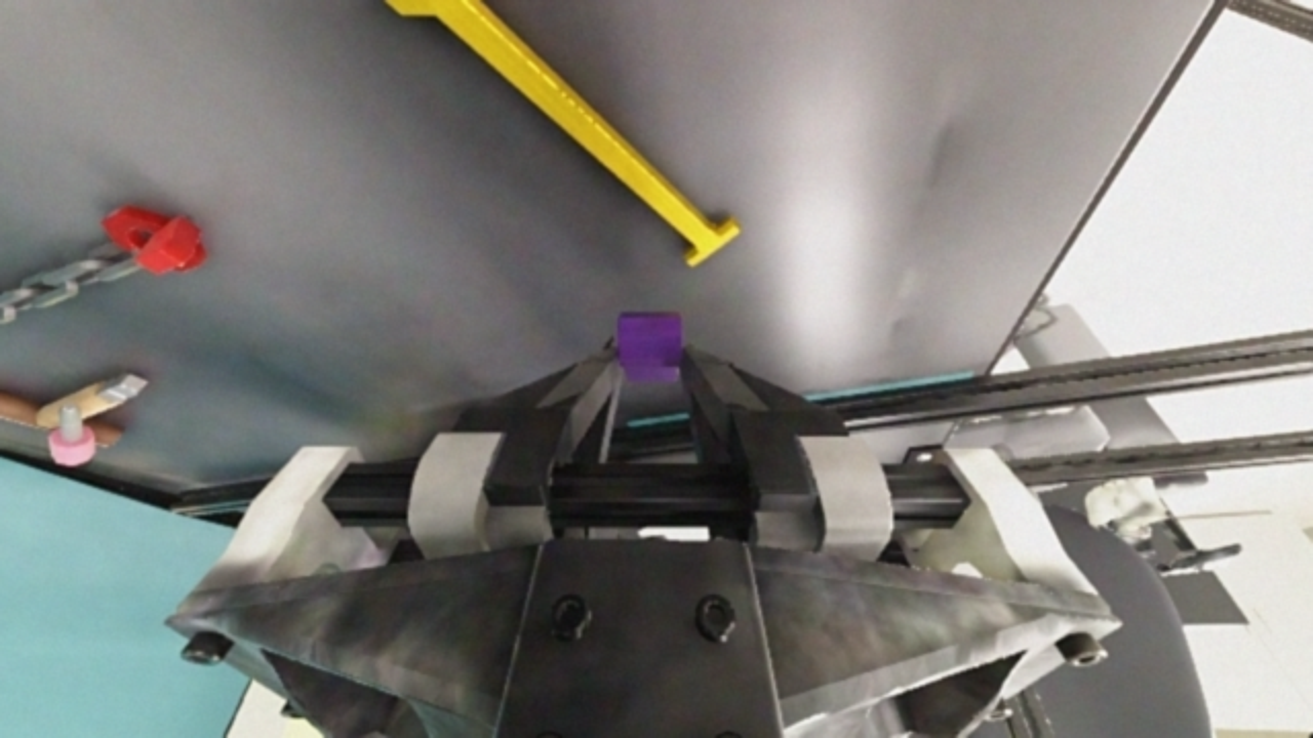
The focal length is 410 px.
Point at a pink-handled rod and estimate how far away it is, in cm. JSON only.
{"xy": [64, 443], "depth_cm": 26.6}
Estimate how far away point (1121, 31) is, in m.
0.114
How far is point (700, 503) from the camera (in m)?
0.083
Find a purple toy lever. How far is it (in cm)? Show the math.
Location: (661, 335)
Edges: (618, 346), (680, 346)
Span in the image = 680 - 618 = 62 px
Actual span ~ 2.1 cm
Distance from the camera = focal length * actual span / span in the image = 410 * 2.1 / 62 = 13.9 cm
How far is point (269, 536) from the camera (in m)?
0.075
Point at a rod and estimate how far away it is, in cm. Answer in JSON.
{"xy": [665, 197], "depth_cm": 14.6}
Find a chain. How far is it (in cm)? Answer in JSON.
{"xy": [185, 251], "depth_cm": 14.8}
